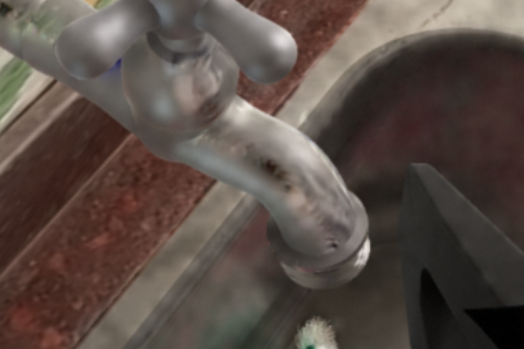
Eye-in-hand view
forward TCP travel left to the point at (431, 84) - 336 mm
fingertips → the point at (129, 70) - 82 mm
measured fingertip distance to the point at (369, 29) - 393 mm
the point at (431, 84) lateral side vs the fingertips - right
